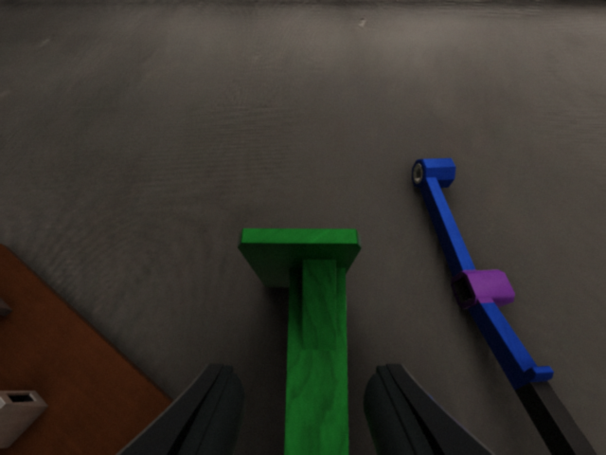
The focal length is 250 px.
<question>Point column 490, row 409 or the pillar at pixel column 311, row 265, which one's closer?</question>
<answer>The pillar at pixel column 311, row 265.</answer>
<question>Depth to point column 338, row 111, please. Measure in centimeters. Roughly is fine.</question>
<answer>Around 26 cm.</answer>
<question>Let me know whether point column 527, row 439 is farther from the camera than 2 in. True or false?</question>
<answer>True.</answer>
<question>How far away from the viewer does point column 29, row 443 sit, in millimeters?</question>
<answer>Around 112 mm.</answer>
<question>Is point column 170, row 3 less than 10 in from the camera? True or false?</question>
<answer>False.</answer>
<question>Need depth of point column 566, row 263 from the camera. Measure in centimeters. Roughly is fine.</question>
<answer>Around 17 cm.</answer>
